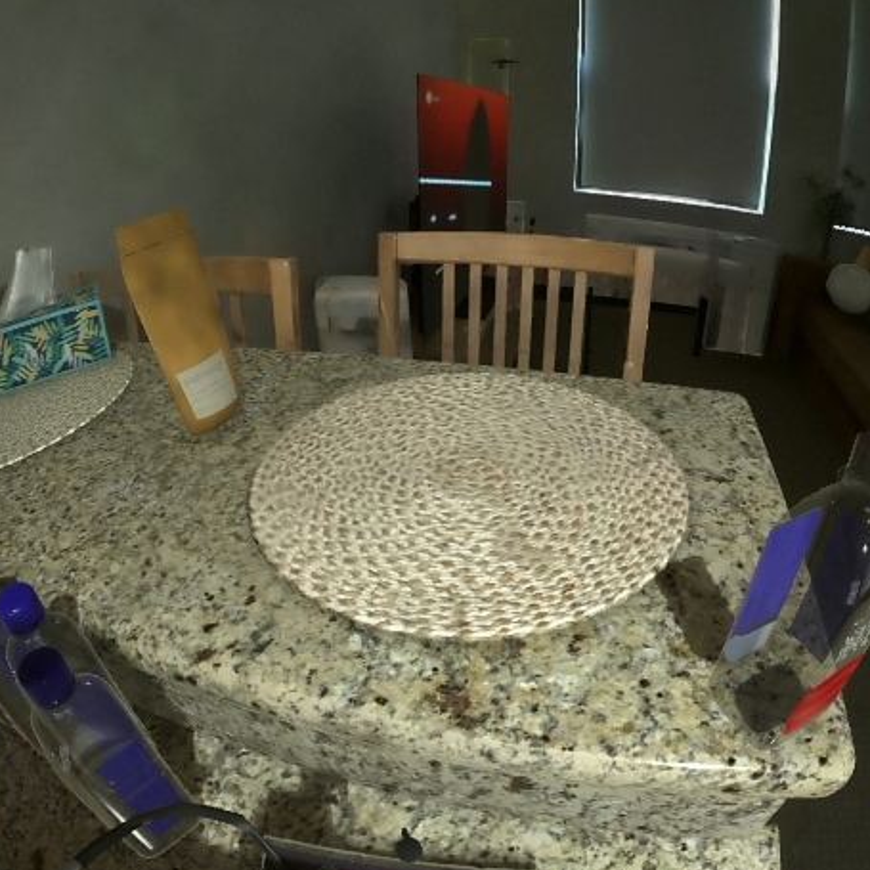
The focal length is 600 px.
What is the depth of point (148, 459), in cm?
53.5
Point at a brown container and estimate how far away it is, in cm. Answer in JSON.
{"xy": [194, 331], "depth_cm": 54.7}
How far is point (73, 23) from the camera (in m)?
0.791
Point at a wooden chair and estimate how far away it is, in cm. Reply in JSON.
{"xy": [457, 251], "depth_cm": 98.8}
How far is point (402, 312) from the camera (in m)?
1.535
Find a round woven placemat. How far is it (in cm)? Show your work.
Position in the image: (392, 482)
Endpoints: (247, 507), (687, 507)
Size in the image = 687 − 247 = 440 px
Physical size ≈ 36.0 cm
Distance from the camera = focal length × physical size / size in the image = 600 × 36.0 / 440 = 49.1 cm
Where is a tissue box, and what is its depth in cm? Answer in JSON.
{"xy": [8, 362], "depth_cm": 65.1}
